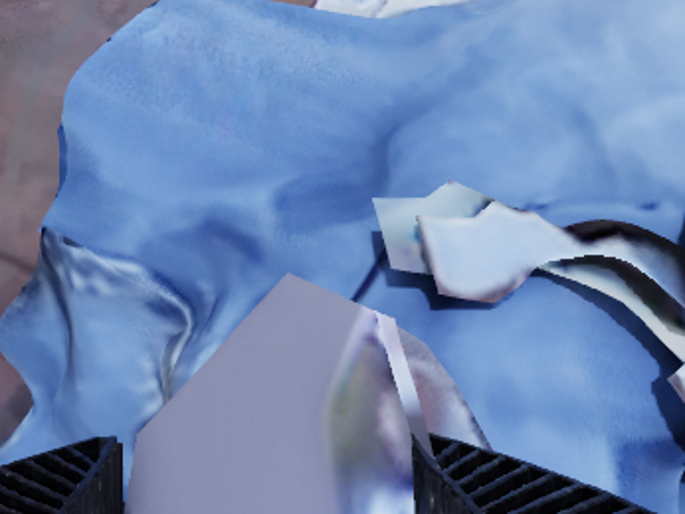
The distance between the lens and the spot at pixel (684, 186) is 7.2 in.
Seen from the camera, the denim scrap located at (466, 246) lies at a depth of 5.8 in.
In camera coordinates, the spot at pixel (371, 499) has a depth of 4.2 in.
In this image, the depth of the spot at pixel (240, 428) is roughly 4.3 in.
